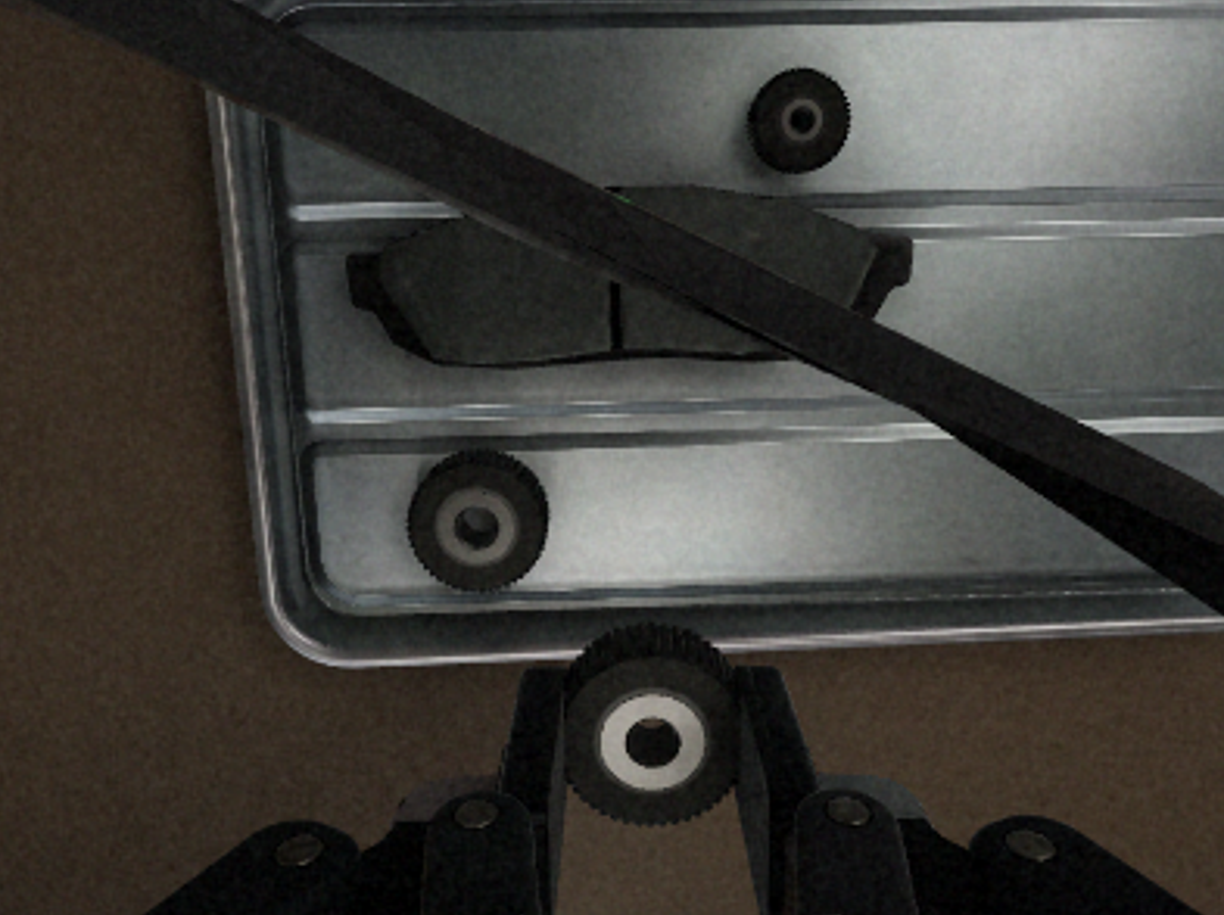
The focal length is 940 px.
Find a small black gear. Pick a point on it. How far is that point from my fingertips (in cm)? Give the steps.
Where the fingertips would meet: pixel (650, 718), depth ≈ 15.4 cm
Small black gear: pixel (783, 135), depth ≈ 19.0 cm
Ahead = object depth − fingertip depth = 19.0 − 15.4 = 3.6 cm
Right of the fingertips ≈ 2.8 cm
Down from the fingertips ≈ -10.7 cm
Straight-line distance = √(ahead² + right² + down²) = √(3.6² + 2.8² + (-10.7)²) = 11.6 cm
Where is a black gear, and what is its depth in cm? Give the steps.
Location: (674, 667)
Edges: (652, 623), (652, 827)
Size in pixels = 827 − 623 = 204 px
Actual size ≈ 3.2 cm
Distance from the camera = focal length × actual size ÷ size in pixels = 940 × 3.2 ÷ 204 = 14.7 cm
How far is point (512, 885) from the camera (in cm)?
9.6
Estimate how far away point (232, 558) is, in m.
0.221
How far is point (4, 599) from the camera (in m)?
0.222
